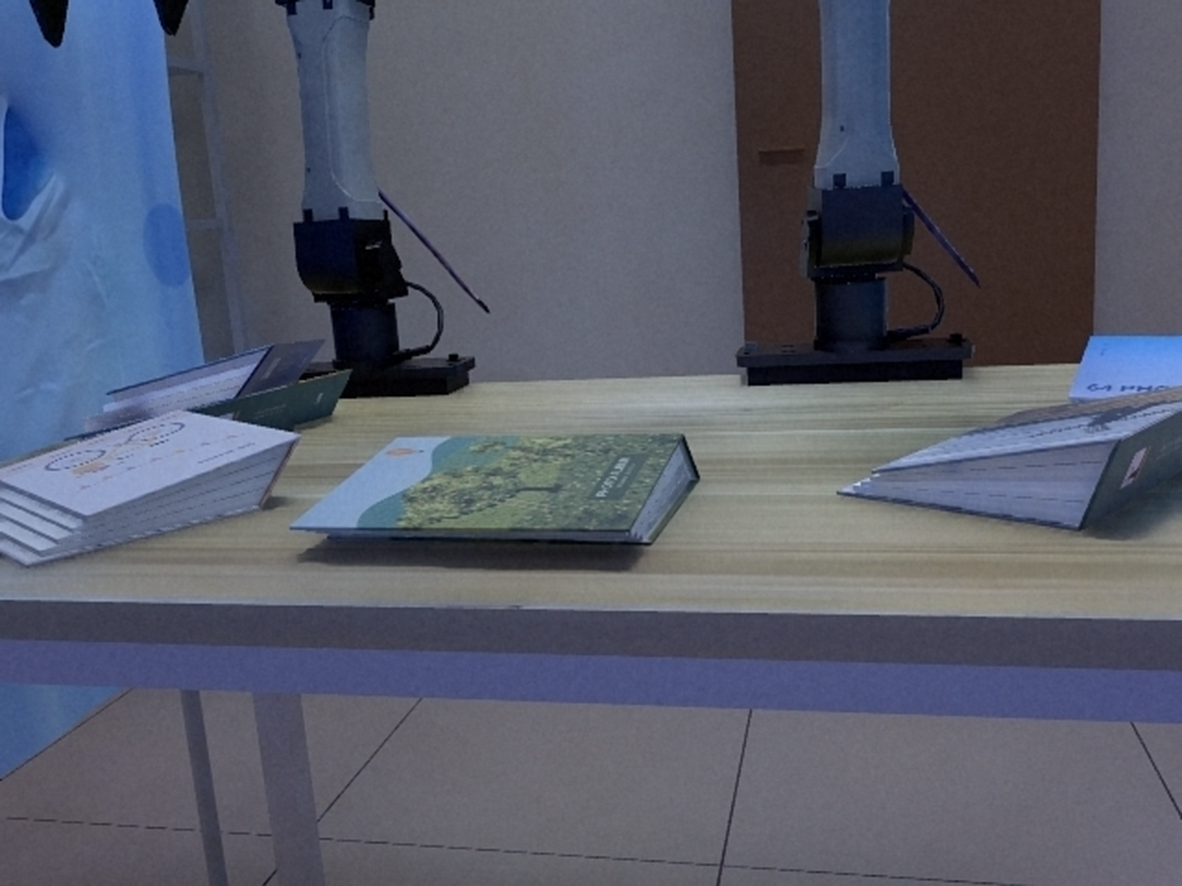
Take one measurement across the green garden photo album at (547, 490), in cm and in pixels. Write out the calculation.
Real size ≈ 19.8 cm
Edge pixels: (334, 490), (692, 490)
Size in the image = 692 - 334 = 358 px
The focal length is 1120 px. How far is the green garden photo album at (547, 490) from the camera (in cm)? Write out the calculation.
Distance from the camera = focal length · real size / size in the image = 1120 · 19.8 / 358 = 61.9 cm
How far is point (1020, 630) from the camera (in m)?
0.424
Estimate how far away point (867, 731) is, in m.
1.904
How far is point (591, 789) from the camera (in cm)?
177.9
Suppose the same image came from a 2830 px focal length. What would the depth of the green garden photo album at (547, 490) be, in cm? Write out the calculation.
Distance from the camera = focal length · real size / size in the image = 2830 · 19.8 / 358 = 156.5 cm
